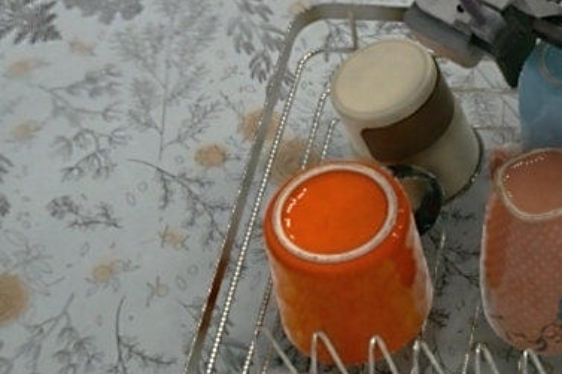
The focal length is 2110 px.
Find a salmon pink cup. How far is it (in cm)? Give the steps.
Location: (552, 304)
Endpoints: (552, 146), (552, 354)
Span in the image = 354 - 146 = 208 px
Physical span ~ 12.2 cm
Distance from the camera = focal length * physical span / span in the image = 2110 * 12.2 / 208 = 123.8 cm
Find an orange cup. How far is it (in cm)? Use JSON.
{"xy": [328, 274], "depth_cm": 115.1}
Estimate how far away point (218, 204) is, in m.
1.34
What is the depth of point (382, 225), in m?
1.17
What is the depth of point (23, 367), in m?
1.27
